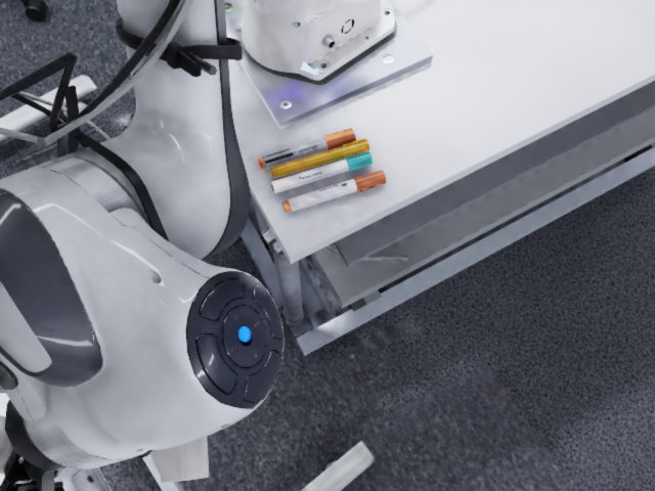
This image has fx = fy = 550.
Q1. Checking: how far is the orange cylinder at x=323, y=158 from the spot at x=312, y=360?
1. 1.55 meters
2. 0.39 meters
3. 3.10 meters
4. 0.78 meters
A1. 4. 0.78 meters

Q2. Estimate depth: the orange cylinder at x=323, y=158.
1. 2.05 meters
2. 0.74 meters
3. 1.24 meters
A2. 2. 0.74 meters

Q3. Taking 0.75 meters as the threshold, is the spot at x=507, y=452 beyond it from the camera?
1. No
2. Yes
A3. 2. Yes

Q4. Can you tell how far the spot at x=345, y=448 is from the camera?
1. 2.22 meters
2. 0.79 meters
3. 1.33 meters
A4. 3. 1.33 meters

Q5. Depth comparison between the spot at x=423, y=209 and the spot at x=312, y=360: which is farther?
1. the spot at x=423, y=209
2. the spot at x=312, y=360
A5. 2. the spot at x=312, y=360

